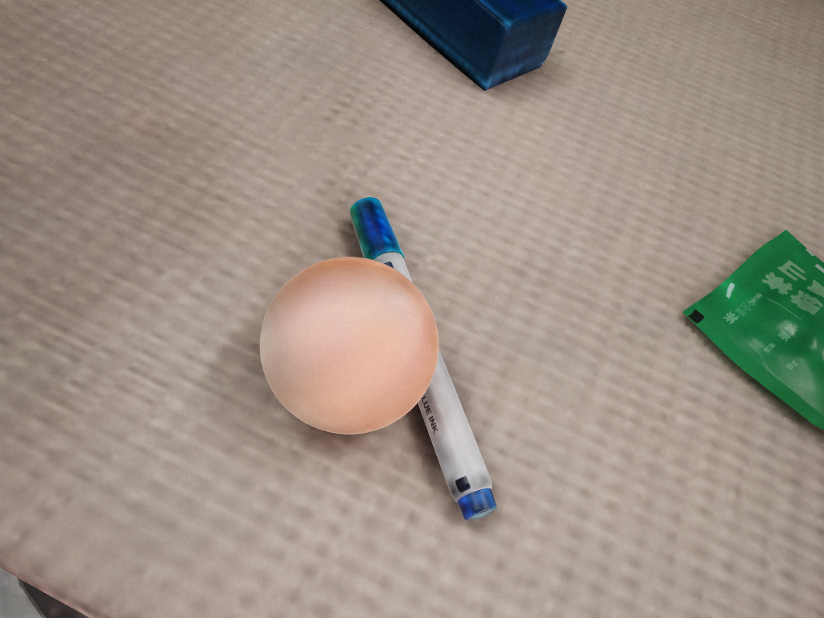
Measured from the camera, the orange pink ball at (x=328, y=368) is 189 millimeters away.
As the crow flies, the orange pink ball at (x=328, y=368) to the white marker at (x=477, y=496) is 70 millimeters.
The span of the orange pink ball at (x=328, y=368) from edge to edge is 58 millimeters.
